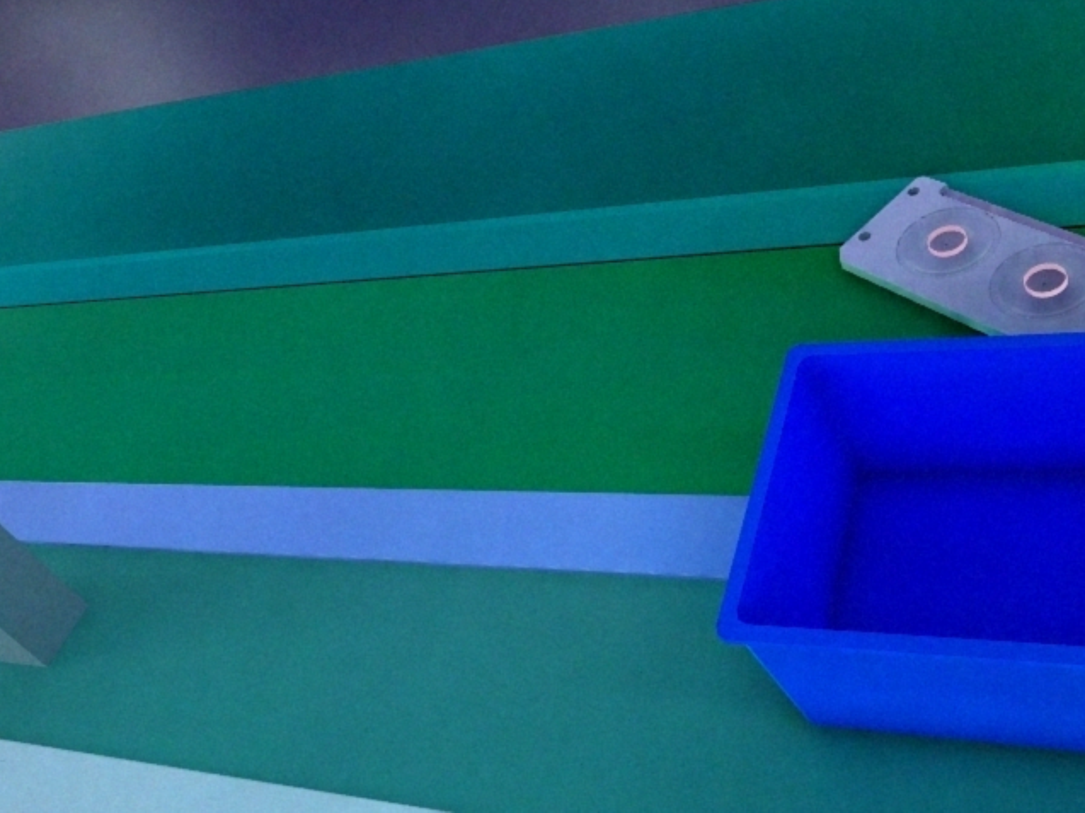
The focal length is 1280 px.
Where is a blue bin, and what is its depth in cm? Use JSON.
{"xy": [1033, 469], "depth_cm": 54.4}
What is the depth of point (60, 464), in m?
0.843
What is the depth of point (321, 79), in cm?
114.3
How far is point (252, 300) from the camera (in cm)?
90.4
